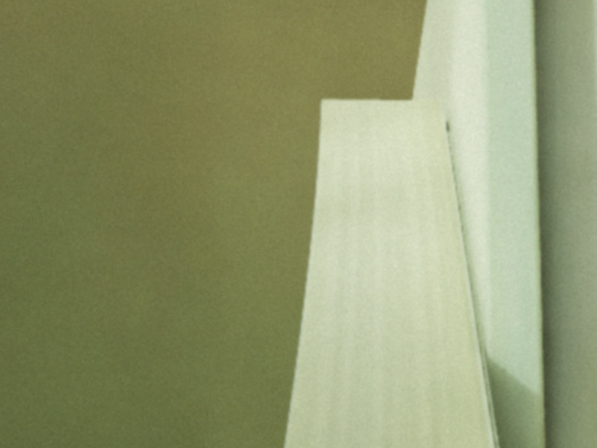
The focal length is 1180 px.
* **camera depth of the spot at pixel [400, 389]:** 174 millimetres
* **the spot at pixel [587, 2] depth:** 206 millimetres
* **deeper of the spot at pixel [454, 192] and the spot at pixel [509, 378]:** The spot at pixel [454, 192]
